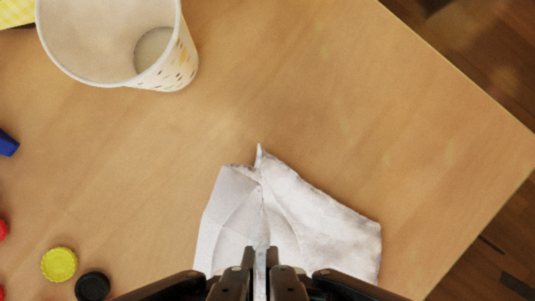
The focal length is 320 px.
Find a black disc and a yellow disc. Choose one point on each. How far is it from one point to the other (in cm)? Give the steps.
Black disc: pixel (94, 292), depth: about 29.6 cm
Yellow disc: pixel (57, 258), depth: about 29.6 cm
Offset in the image plane: about 4.6 cm
Depth offset = 29.6 - 29.6 = 0.0 cm
Total distance = sqrt(offset in the image plane^2 + depth offset^2) = sqrt(4.6^2 + 0.0^2) = 4.6 cm
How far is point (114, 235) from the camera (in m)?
0.300
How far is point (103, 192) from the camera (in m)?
0.299
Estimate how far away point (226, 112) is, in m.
0.299
